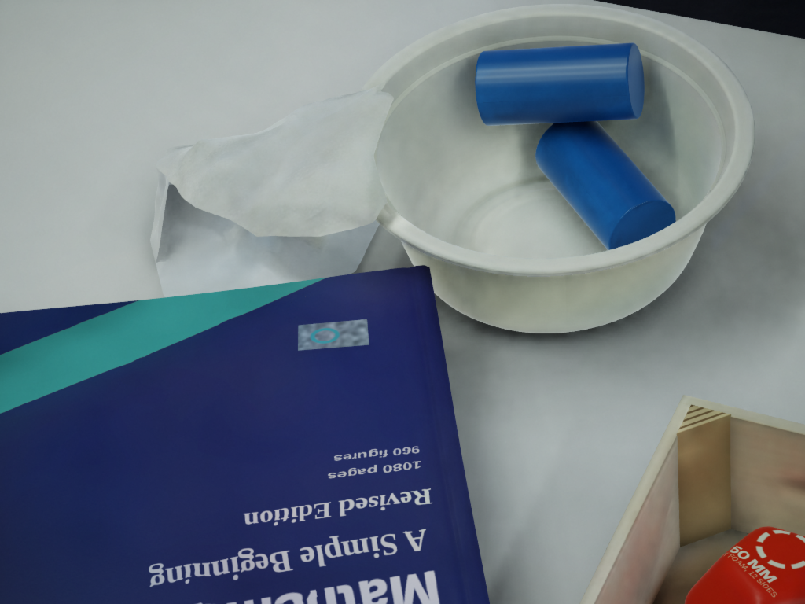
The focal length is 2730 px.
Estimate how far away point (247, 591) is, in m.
0.89
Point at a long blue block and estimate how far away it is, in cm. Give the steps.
Position in the image: (611, 69)
Edges: (475, 89), (643, 80)
Size in pixels = sqrt((643 - 475)^2 + (89 - 80)^2) = 168 px
Physical size: about 6.5 cm
Distance from the camera = focal length * physical size / size in pixels = 2730 * 6.5 / 168 = 105.6 cm
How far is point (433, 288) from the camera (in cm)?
103.2
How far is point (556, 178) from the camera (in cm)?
106.1
